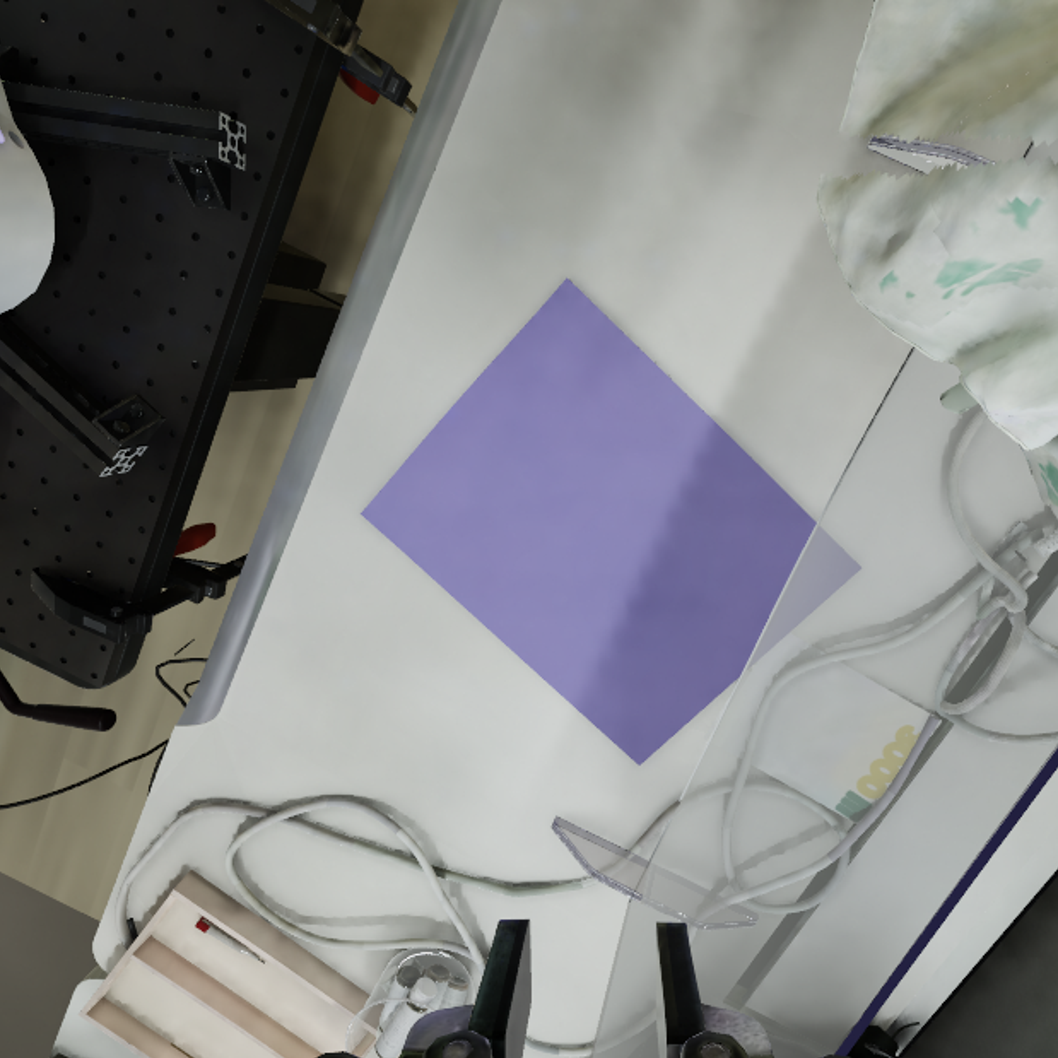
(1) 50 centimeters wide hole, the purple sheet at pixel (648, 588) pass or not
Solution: yes
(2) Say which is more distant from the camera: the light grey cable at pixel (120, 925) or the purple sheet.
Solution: the light grey cable
